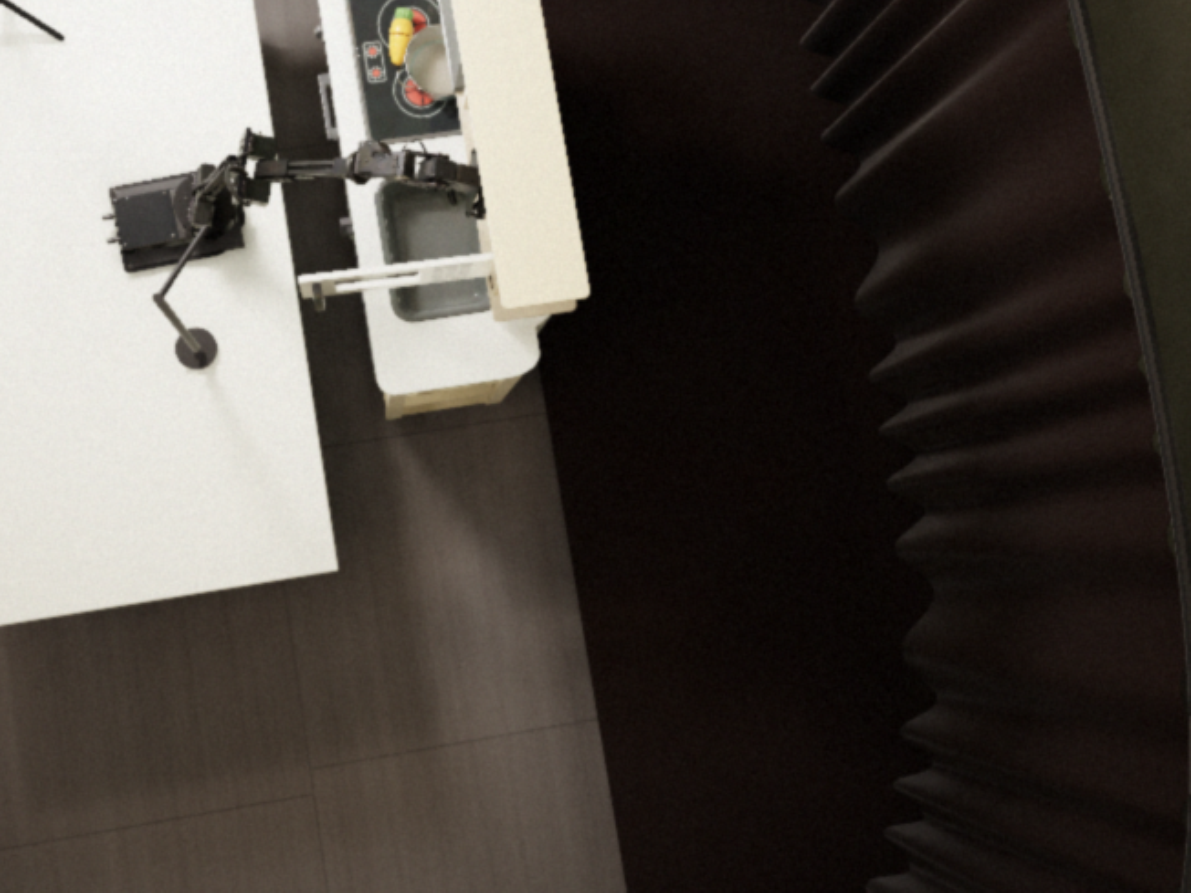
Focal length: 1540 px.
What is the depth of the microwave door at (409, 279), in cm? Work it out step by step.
Real size ≈ 26.7 cm
Opposite edges: (301, 293), (489, 270)
Size in the image = √((489 − 301)² + (293 − 270)²) = 189 px
Distance from the camera = focal length × real size ÷ size in the image = 1540 × 26.7 ÷ 189 = 217.6 cm
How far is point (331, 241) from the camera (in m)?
3.049
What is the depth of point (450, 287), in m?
2.555
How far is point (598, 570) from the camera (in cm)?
300.1
